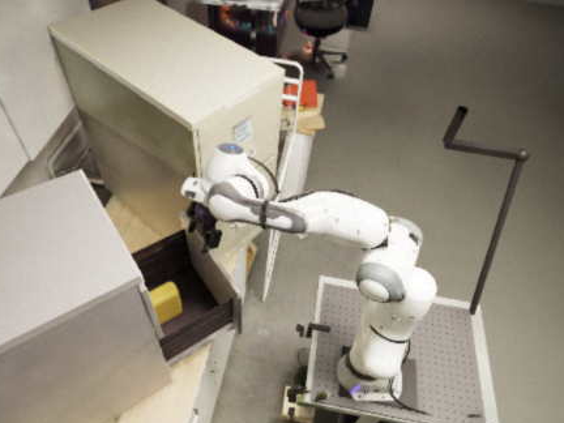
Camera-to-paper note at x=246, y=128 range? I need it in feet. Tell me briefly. Approximately 4.3 ft.
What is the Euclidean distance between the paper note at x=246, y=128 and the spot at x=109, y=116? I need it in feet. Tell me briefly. I get 1.7 ft.
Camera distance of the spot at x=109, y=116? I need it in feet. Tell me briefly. 4.7 ft from the camera.
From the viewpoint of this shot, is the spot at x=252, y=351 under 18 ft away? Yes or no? Yes.
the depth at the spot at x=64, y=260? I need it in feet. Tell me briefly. It's roughly 3.0 ft from the lens.
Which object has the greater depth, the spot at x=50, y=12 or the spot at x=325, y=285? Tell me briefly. The spot at x=325, y=285 is farther.
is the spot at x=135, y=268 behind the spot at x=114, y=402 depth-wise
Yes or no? No.
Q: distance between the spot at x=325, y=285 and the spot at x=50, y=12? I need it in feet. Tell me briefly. The distance is about 4.5 ft.
